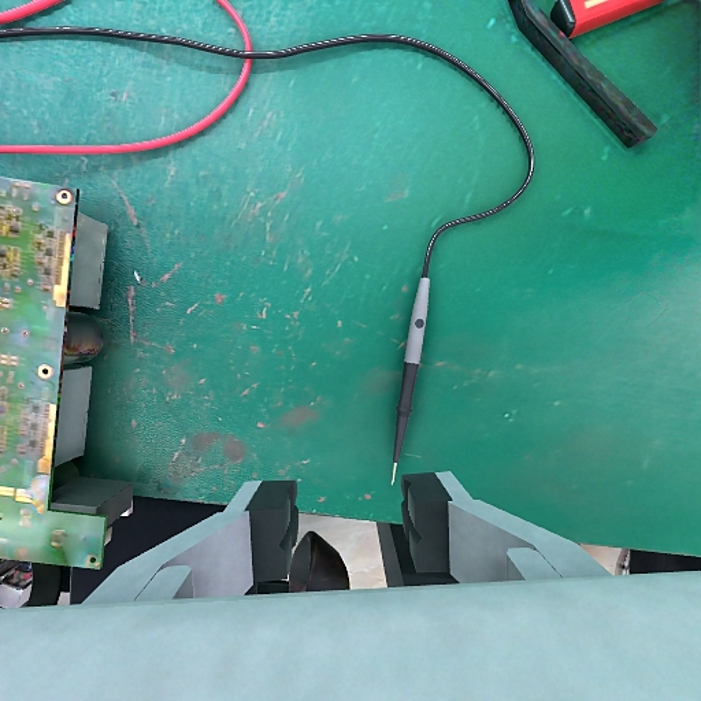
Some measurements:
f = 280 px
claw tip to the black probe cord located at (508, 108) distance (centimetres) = 23.9
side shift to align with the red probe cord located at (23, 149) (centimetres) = left 18.7
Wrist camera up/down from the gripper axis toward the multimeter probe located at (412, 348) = up
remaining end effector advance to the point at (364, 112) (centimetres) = 9.8
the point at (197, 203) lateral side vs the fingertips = left
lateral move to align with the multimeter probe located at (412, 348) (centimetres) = right 4.1
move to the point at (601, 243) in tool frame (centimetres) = right 16.9 / up 11.3 / forward 10.0
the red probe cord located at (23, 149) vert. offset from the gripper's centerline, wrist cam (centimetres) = up 15.8
